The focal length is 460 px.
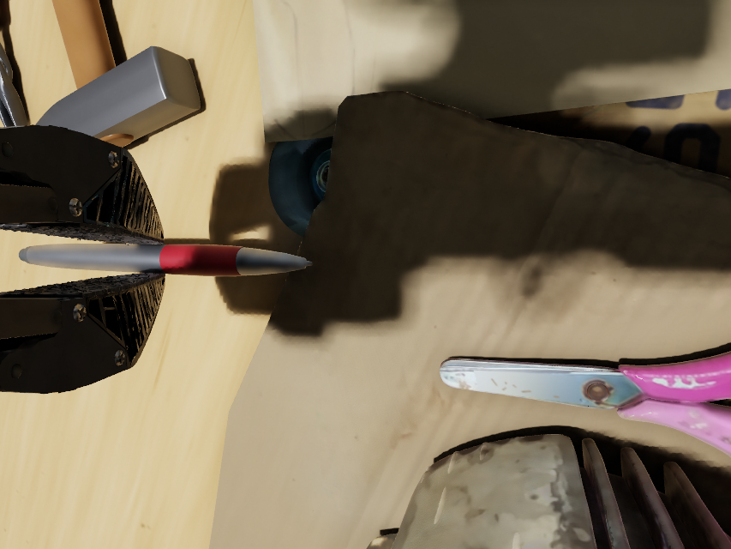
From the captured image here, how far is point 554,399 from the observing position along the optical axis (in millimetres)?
162

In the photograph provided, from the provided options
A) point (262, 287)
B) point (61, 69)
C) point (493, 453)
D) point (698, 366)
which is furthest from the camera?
point (61, 69)

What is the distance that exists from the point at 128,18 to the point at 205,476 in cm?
23.9

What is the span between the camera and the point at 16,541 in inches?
12.40

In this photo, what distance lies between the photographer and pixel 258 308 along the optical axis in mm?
219

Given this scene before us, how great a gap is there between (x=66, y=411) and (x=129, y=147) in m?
0.170

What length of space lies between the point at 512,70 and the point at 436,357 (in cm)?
10.8

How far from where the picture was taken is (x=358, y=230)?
0.563 ft

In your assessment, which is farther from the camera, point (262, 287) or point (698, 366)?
point (262, 287)

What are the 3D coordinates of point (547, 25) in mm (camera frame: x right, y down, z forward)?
(62, -85, 162)

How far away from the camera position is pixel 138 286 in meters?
0.149

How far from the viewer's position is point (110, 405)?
263 mm

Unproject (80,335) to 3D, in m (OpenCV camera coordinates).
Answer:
(-0.075, 0.016, 0.116)

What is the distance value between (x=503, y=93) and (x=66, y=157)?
142mm

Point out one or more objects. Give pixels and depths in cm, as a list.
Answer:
- pliers (0,66): 24.1 cm

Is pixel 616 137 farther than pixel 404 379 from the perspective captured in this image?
No

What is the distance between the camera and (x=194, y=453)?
0.807ft

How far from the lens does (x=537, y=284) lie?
16.7 cm
